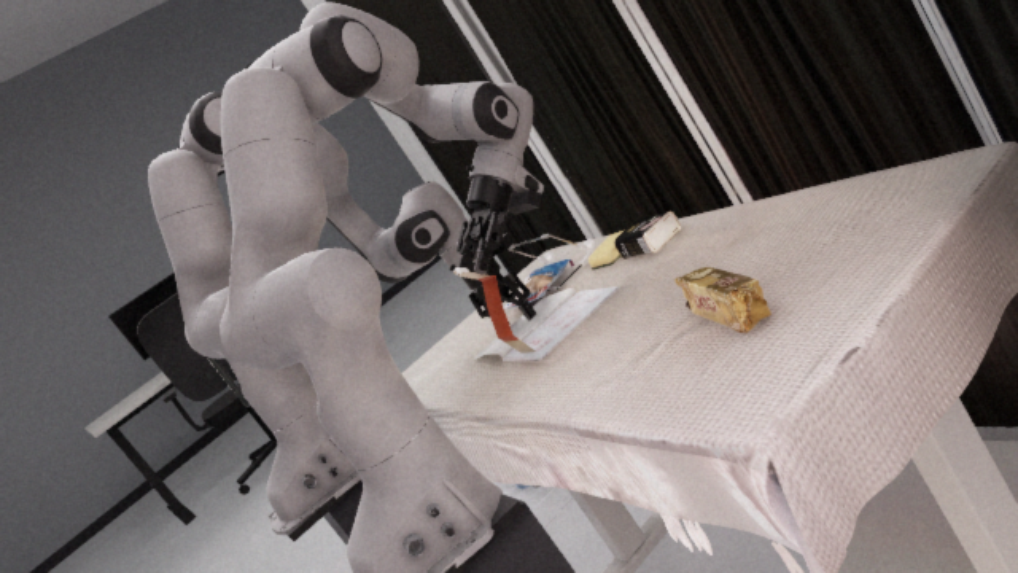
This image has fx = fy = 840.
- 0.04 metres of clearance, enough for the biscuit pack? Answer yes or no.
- No
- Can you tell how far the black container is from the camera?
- Somewhere near 1.56 metres.
